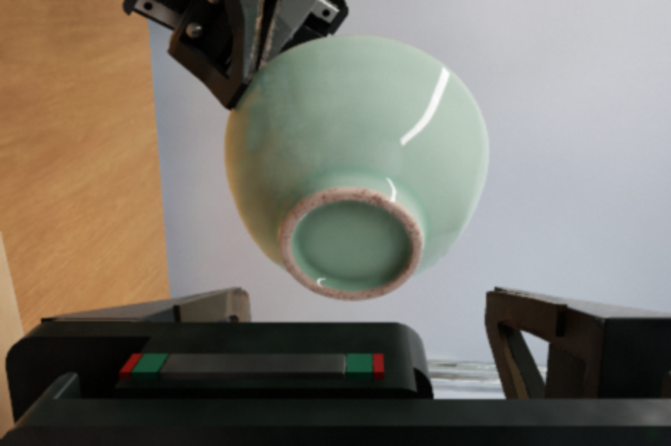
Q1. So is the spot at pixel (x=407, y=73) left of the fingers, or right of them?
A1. right

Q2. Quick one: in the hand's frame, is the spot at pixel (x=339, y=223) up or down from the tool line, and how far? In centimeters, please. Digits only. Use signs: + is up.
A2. 1.9

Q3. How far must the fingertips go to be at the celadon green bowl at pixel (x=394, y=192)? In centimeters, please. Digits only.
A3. 4.1

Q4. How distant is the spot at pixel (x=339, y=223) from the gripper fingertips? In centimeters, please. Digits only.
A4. 3.6

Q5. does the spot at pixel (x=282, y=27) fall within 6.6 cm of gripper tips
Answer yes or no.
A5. No.

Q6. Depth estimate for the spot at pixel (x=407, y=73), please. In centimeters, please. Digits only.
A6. 21.2

